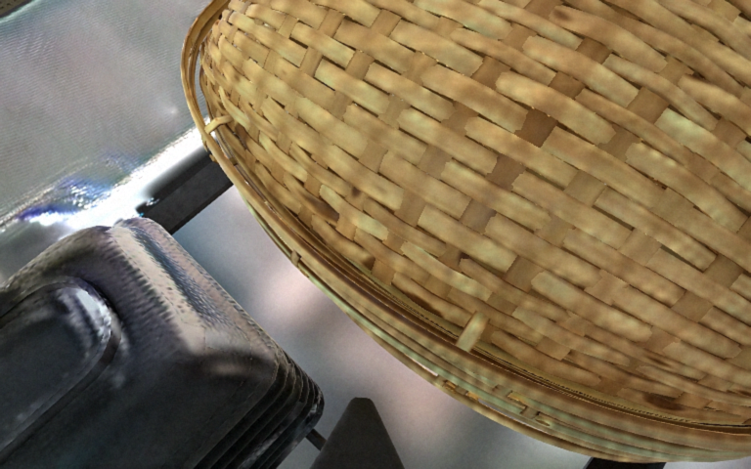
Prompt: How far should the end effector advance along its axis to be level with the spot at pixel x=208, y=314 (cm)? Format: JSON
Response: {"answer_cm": 1.1}

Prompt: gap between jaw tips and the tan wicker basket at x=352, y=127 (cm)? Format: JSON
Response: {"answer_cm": 6.5}

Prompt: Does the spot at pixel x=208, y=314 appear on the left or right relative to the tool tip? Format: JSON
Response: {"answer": "left"}

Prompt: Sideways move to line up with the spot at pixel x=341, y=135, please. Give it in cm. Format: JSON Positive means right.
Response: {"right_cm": -0.3}

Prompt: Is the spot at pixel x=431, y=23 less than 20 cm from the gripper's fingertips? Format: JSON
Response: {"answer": true}

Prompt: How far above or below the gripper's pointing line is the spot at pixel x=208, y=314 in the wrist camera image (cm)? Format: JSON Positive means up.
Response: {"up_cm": 2.0}

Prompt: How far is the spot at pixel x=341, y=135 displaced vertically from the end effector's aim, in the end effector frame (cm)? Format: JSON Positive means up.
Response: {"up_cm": 6.3}

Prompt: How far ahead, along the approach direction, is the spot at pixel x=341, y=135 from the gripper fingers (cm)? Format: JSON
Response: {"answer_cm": 0.5}

